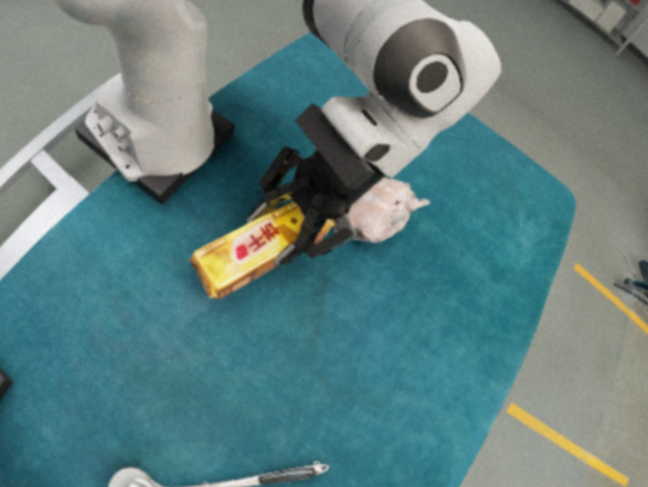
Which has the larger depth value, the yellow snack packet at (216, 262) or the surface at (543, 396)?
surface at (543, 396)
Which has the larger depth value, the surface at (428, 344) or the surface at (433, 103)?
surface at (428, 344)
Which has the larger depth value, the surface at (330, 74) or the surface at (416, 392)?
surface at (330, 74)
